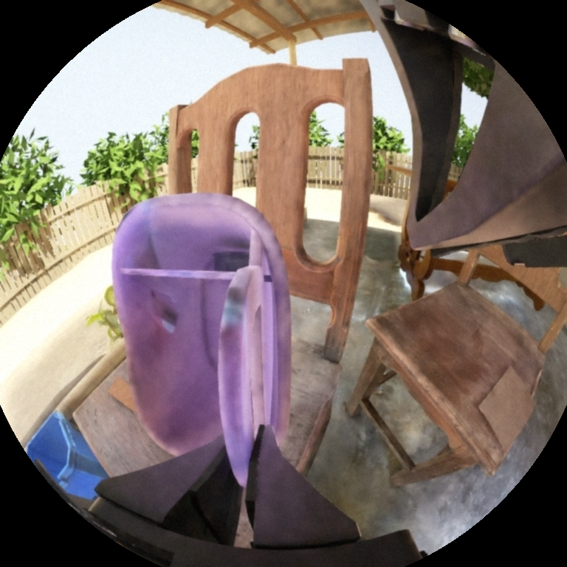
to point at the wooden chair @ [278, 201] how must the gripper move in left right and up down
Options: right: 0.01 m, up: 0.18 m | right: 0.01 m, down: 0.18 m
right: 0.01 m, up: 0.18 m
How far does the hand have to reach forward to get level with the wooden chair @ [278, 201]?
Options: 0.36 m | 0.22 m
0.22 m
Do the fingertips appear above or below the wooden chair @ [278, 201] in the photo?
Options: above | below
below
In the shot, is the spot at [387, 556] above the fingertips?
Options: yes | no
no
